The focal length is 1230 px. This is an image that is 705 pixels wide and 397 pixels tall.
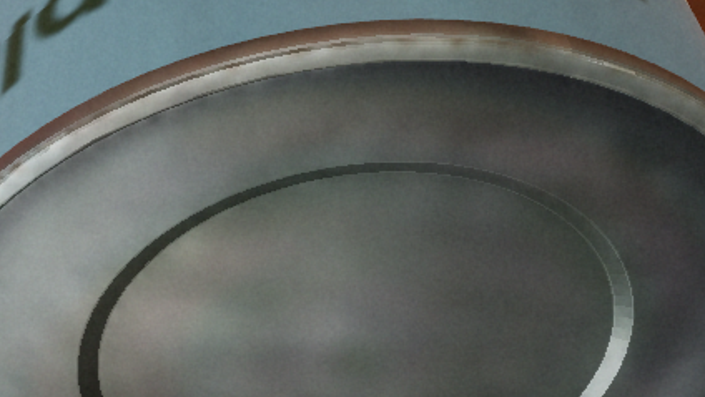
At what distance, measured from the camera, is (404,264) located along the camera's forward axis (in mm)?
85

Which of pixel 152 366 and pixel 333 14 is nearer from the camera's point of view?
pixel 333 14

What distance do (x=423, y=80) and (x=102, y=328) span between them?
0.029 metres

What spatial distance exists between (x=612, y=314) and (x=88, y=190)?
0.131 feet

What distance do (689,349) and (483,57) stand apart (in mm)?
39

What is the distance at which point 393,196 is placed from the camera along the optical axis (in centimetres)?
8.0

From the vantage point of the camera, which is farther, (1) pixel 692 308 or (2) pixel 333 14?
(1) pixel 692 308

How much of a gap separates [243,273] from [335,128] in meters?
0.014

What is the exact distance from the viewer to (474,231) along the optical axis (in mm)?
83

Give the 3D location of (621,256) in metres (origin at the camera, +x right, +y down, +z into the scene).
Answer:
(0.019, 0.004, 0.086)

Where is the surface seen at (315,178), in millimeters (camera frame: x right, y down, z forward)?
(-2, -1, 78)

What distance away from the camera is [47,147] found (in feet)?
0.222

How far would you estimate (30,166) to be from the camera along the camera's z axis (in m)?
0.068

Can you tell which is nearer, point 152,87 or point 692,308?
point 152,87

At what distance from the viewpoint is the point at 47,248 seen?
7.8cm

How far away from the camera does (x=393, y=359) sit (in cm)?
9.2

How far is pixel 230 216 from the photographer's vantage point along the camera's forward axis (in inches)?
3.12

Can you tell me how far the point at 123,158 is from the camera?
74 mm

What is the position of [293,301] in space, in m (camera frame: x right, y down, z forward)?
(-0.004, 0.007, 0.086)
